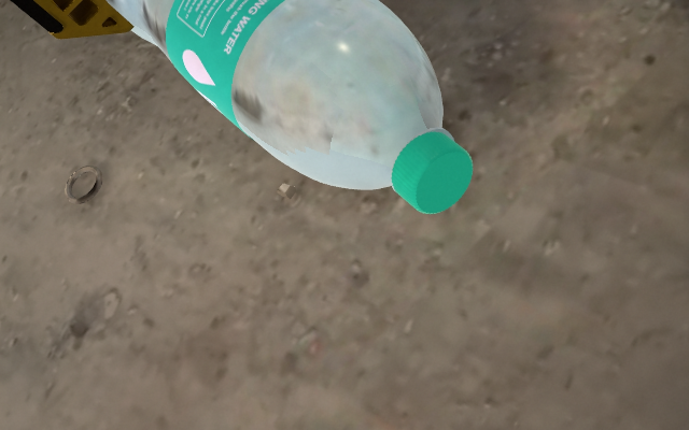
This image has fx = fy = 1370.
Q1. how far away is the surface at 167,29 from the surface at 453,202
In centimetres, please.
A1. 16.8 cm

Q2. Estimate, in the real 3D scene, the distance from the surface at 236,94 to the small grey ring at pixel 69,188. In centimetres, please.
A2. 14.0 cm

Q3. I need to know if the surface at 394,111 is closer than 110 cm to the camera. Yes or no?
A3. yes

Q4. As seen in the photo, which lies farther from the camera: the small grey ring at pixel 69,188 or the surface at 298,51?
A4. the small grey ring at pixel 69,188

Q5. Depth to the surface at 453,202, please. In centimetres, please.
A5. 55.3 cm

